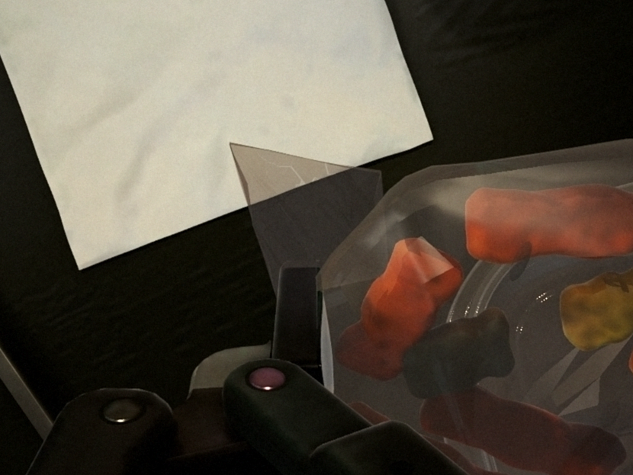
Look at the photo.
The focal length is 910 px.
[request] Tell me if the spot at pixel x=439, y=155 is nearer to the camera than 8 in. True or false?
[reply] false
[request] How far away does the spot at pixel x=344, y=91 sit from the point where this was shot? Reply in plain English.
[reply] In this image, the depth of the spot at pixel x=344, y=91 is roughly 40 cm.
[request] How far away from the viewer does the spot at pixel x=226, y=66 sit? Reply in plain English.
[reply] The estimated depth of the spot at pixel x=226, y=66 from the camera is 40 cm.
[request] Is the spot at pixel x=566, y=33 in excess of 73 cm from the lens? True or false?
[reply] false
